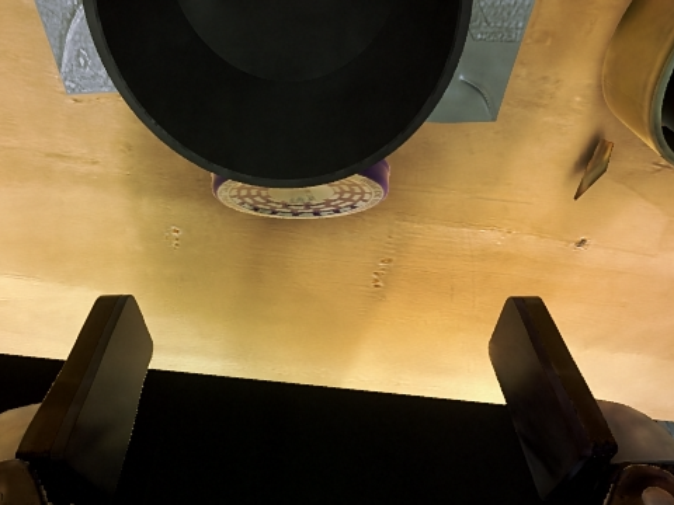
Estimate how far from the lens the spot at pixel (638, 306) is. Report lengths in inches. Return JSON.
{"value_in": 10.4}
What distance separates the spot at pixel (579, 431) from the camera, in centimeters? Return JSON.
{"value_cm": 8.1}
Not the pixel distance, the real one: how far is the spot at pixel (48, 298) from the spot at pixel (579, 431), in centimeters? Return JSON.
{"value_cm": 25.2}
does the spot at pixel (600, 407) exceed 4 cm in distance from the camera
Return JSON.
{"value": true}
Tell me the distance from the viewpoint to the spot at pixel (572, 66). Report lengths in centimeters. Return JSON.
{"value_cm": 17.0}
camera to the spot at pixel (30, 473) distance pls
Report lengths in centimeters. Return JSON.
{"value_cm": 6.8}
